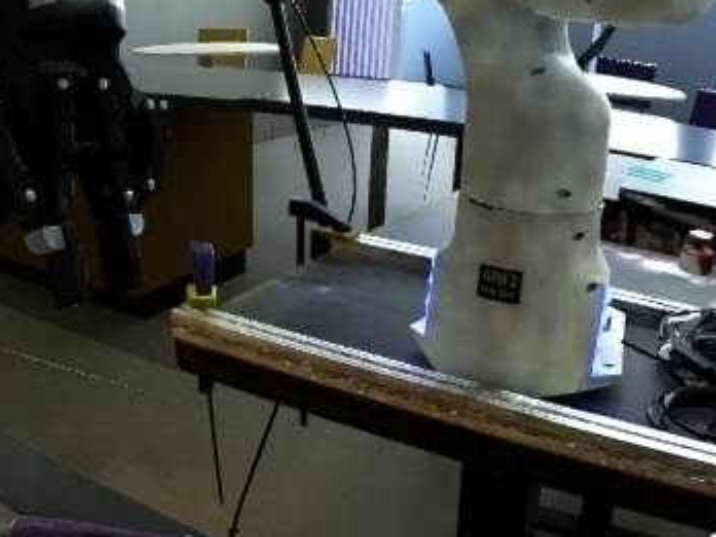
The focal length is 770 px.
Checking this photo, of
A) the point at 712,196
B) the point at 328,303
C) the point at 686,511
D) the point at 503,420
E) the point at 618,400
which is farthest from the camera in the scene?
the point at 712,196

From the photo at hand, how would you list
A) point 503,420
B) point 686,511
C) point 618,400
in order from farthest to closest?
point 618,400 > point 503,420 > point 686,511

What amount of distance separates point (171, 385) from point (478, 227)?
181.7 centimetres

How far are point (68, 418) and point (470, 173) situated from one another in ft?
5.87

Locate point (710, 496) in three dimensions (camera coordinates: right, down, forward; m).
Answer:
(0.236, 0.155, 0.466)

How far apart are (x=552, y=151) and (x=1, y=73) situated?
352 millimetres

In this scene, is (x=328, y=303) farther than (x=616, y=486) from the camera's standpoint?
Yes

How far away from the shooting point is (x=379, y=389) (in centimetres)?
58.6

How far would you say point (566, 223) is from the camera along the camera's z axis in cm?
53.4

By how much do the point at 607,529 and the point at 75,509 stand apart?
4.434ft

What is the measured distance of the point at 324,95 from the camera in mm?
2209

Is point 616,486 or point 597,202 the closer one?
point 616,486

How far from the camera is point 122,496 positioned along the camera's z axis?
0.35 m

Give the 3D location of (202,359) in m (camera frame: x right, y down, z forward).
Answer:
(-0.140, 0.078, 0.681)

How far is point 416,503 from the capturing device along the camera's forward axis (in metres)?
1.70

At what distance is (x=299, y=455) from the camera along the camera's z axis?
6.195 ft

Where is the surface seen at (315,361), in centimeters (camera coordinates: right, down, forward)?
(-3.4, 7.3, 61.1)

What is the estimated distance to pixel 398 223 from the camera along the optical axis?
3.440 feet

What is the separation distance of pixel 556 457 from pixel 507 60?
28.3cm

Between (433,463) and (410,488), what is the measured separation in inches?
4.77

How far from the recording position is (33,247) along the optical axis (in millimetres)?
337

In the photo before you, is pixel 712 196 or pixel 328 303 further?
pixel 712 196

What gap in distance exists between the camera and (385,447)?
192.6 centimetres
